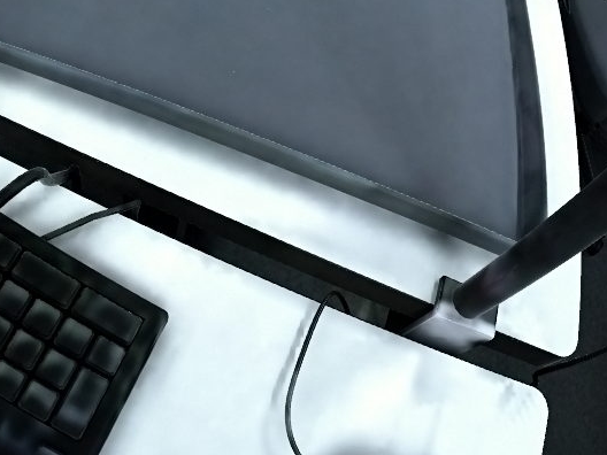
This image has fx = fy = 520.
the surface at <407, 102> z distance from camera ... 0.401 meters
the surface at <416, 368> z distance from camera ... 0.317 meters
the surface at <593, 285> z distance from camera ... 1.331 meters
